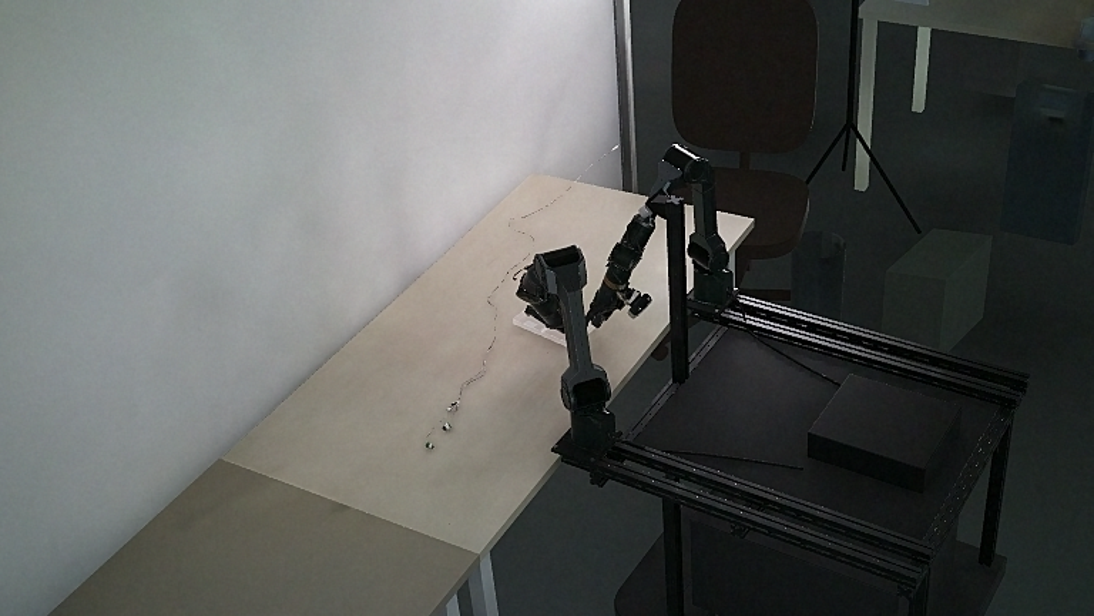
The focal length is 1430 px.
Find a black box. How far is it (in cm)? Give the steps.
Pixel: (885, 438)
Endpoints: (822, 412), (947, 451)
Apparent size = √((947 − 822)² + (451 − 412)²) = 131 px
True size ≈ 27.4 cm
Depth = focal length × true size ÷ apparent size = 1430 × 27.4 ÷ 131 = 299.1 cm
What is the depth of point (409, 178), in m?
3.627
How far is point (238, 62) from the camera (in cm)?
297.1
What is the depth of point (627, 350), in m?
3.438
